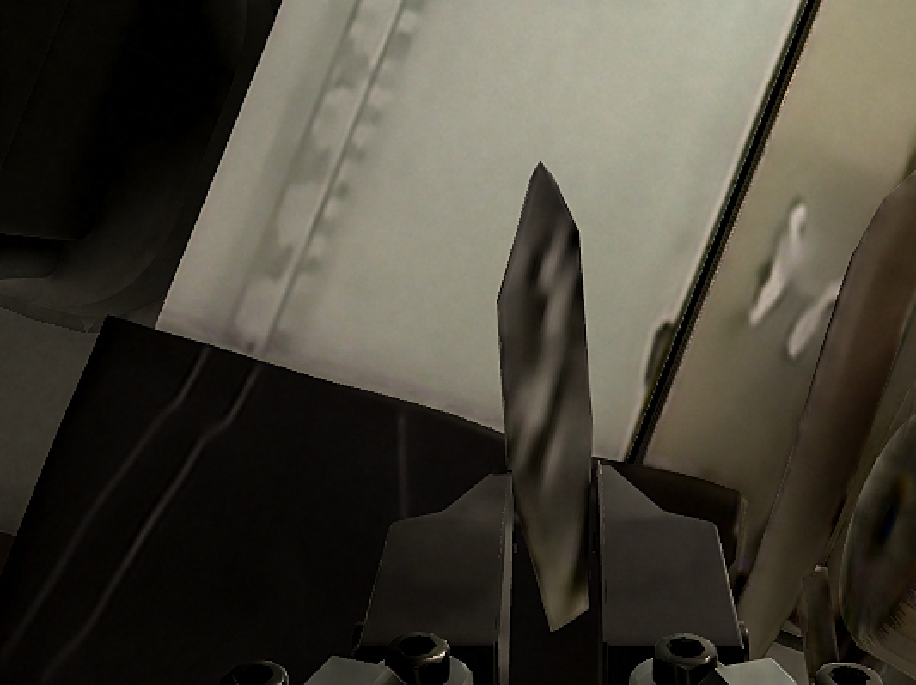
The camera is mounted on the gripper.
**In the gripper frame, what is the left/right and up/down move toward the sewing machine reverse lever? (Unit: cm) Just the number. Use signs: + is right and down.**
(4, 5)

**find the forward offset of the sewing machine reverse lever from the fingertips along the gripper's axis
(Unit: cm) Just the number.**
5

